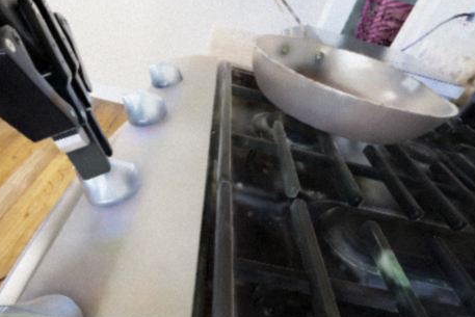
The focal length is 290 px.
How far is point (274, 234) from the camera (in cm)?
25.9
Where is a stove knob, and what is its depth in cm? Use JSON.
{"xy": [119, 177], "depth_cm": 21.5}
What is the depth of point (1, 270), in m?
1.09
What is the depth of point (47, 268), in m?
0.18
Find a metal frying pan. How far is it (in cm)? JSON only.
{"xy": [315, 99], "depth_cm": 30.1}
